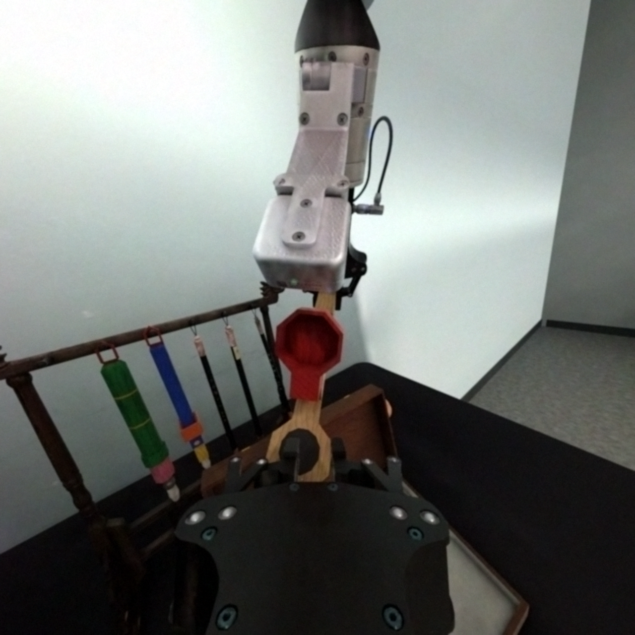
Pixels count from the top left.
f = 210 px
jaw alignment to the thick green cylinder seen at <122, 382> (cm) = 20.8 left / 2.9 up
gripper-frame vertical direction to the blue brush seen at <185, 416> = down
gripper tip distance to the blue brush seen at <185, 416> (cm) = 21.7
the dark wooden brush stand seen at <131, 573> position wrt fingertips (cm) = 23.3 left / 21.8 down / 15.4 forward
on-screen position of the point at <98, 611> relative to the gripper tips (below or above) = below
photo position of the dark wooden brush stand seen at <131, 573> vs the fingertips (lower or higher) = lower
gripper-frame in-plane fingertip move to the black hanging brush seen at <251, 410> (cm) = 10.0 left / 3.2 down
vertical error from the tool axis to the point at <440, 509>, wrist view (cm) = 17.8 down
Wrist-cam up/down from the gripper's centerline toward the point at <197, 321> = up
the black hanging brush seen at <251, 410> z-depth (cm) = 32.3
